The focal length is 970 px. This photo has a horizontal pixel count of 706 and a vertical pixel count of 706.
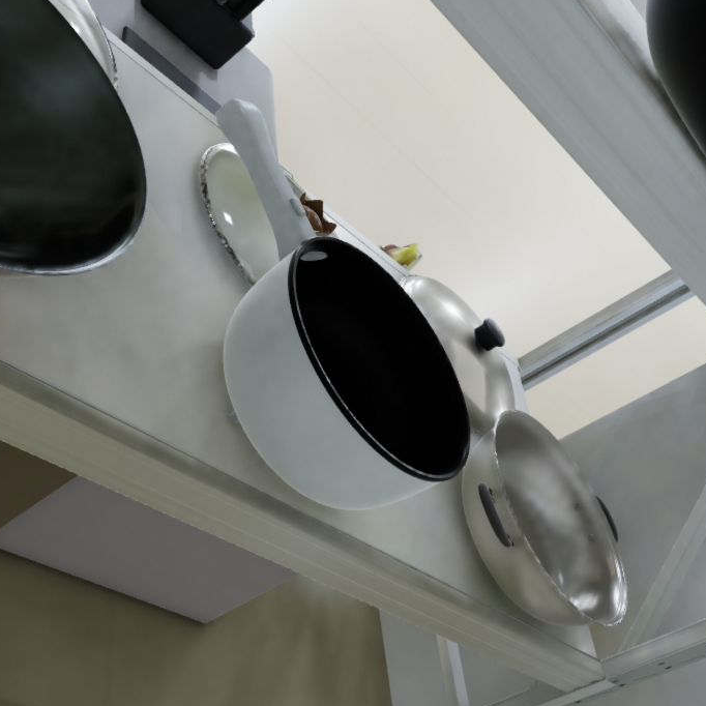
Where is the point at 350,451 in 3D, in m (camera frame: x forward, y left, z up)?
(0.735, 0.002, -0.075)

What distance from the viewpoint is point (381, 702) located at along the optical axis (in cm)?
136.7

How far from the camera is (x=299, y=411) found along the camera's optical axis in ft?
2.404

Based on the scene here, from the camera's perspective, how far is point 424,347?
0.925 m

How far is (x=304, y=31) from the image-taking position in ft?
8.462

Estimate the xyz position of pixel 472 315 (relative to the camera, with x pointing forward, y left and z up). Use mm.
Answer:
(1271, -157, 50)

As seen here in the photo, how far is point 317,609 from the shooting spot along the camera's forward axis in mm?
1358

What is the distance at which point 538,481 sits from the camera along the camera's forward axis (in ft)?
3.892

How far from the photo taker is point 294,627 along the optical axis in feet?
4.261

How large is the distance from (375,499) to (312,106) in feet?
5.633

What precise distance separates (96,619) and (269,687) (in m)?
0.267

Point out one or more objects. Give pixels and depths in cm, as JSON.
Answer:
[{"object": "steel pot", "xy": [560, 564], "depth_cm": 115.6}]

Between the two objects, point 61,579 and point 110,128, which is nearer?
point 110,128

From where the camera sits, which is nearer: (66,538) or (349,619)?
(66,538)

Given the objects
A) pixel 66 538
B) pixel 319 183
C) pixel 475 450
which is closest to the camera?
pixel 66 538

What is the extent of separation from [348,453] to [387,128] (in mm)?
2105

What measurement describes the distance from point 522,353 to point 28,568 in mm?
1837

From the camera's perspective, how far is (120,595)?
1087mm
